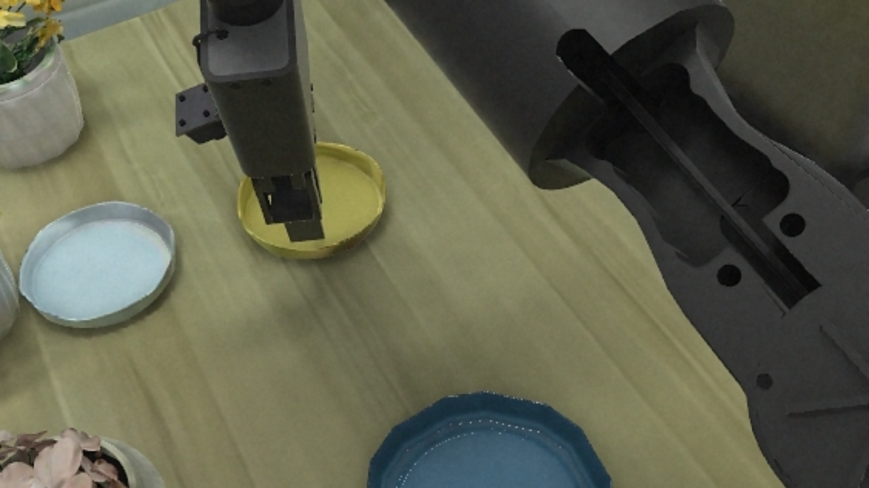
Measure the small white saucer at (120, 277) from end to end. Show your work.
Physical size ≈ 11.3 cm
Edges: (20, 264), (174, 264)
Size in the image = 174 − 20 = 154 px
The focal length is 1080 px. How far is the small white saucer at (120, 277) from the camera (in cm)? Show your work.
Distance = focal length × physical size ÷ size in the image = 1080 × 11.3 ÷ 154 = 79.2 cm
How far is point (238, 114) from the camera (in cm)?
51.6
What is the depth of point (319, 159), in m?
0.82
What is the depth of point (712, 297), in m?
0.28
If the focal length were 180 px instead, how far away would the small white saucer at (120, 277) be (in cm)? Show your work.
Distance = focal length × physical size ÷ size in the image = 180 × 11.3 ÷ 154 = 13.2 cm
